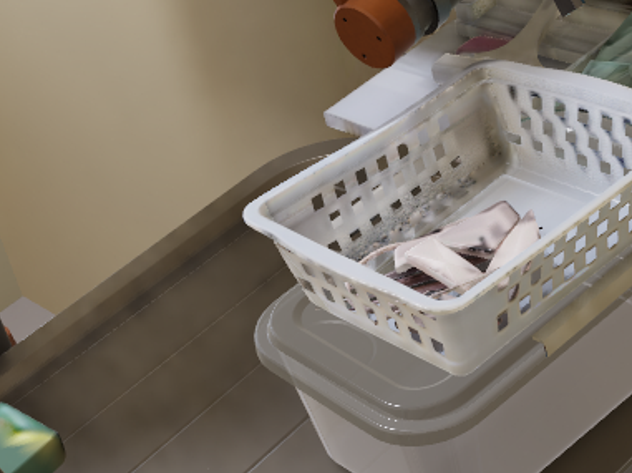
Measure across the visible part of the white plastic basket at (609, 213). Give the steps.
True span ≈ 24.9 cm
Opposite edges: (330, 312), (616, 83)
Span in pixels = √((616 − 330)² + (312 − 83)²) = 366 px
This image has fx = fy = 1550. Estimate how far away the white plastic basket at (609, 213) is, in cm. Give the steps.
Distance = focal length × true span / span in pixels = 1550 × 24.9 / 366 = 105.5 cm
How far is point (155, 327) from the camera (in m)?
1.339
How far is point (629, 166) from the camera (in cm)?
104.7
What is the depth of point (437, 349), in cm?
99.9
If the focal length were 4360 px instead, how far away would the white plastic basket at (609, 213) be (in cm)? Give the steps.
Distance = focal length × true span / span in pixels = 4360 × 24.9 / 366 = 296.6 cm
